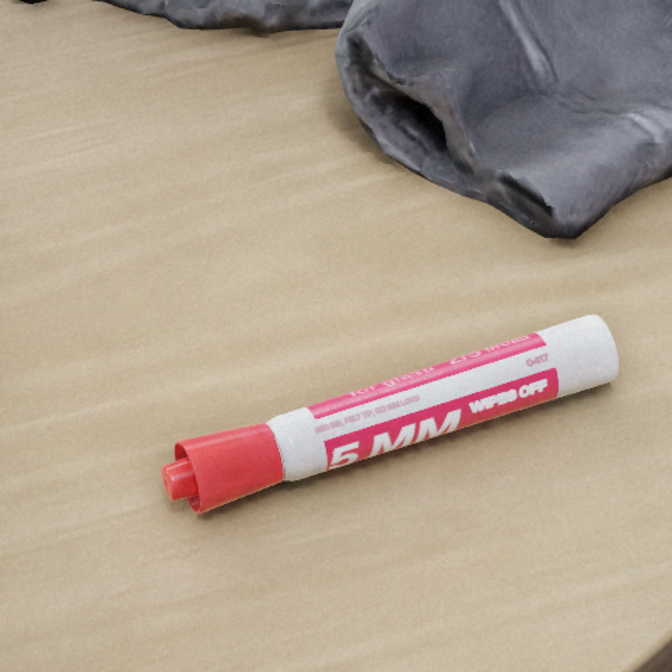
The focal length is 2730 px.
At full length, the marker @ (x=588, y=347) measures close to 3.6 in.
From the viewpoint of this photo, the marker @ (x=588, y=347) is 27.6 in away.
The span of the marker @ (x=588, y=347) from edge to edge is 0.7 in.
